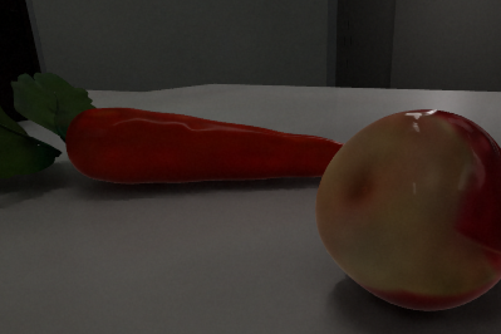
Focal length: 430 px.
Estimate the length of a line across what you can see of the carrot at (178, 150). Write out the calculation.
Real size ≈ 16.5 cm
Endpoints: (20, 113), (287, 176)
Size in pixels = √((287 - 20)² + (176 - 113)²) = 274 px
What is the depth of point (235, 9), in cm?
136.4
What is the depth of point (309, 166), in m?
0.248
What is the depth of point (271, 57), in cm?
144.7
